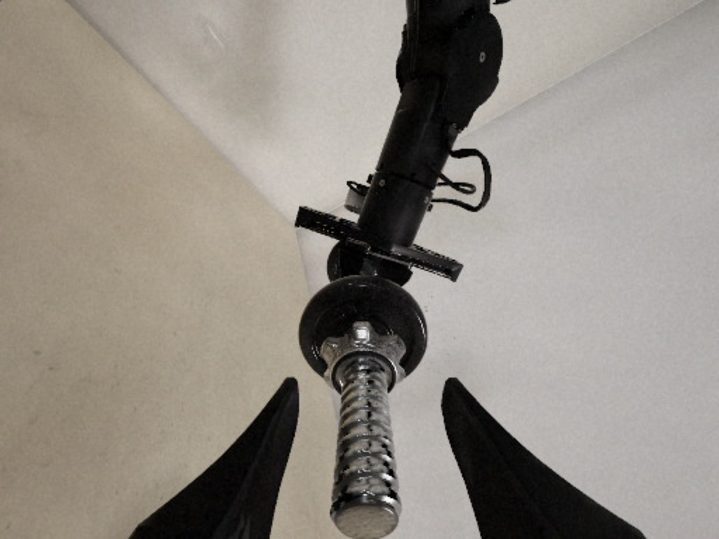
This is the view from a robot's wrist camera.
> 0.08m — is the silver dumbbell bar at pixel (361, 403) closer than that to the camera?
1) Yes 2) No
2
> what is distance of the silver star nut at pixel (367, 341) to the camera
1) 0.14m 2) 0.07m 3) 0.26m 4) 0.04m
1
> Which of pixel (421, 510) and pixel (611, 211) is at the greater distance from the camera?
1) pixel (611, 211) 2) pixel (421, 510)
1
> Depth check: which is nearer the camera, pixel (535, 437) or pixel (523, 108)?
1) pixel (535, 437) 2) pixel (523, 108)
1
